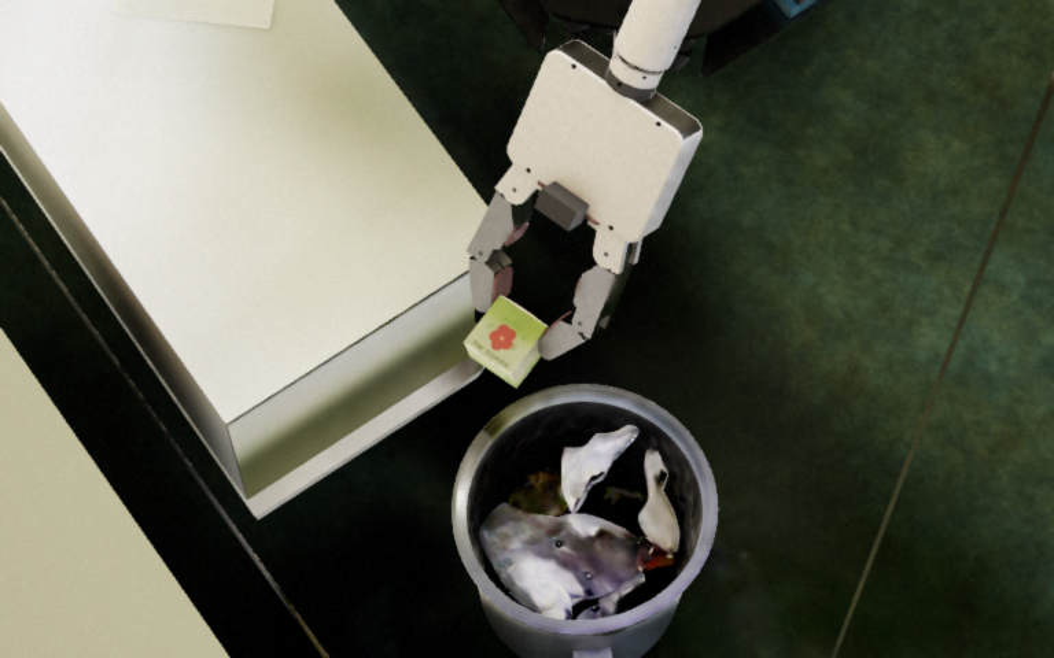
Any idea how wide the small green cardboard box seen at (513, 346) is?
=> 0.07 m
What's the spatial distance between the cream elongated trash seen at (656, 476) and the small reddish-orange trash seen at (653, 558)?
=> 0.09 m
